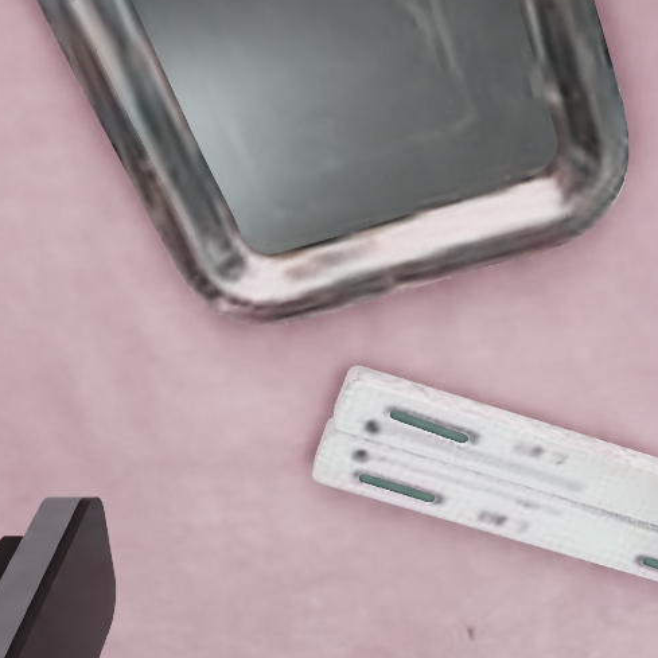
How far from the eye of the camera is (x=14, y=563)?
130 millimetres

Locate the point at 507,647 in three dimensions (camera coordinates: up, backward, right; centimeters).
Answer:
(-17.1, -54.1, 9.7)

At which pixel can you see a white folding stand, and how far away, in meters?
(525, 501), 0.472 meters

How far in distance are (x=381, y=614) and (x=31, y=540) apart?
0.43 metres

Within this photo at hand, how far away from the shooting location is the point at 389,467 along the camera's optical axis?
468 millimetres

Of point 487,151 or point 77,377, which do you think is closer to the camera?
point 487,151

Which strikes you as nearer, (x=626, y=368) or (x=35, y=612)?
(x=35, y=612)

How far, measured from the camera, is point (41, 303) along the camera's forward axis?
0.45 m

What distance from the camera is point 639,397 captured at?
1.479 feet

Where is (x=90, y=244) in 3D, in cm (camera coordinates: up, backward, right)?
(3.7, -43.4, -10.0)

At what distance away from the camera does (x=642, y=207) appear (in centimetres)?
40.2

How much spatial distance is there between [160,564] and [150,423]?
0.09 m

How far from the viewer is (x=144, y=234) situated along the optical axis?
428 mm

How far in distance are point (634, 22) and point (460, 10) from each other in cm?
6.6

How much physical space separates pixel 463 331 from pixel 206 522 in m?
0.17

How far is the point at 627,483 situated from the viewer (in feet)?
1.51

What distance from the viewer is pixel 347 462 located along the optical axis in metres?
0.47

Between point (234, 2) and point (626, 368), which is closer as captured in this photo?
point (234, 2)
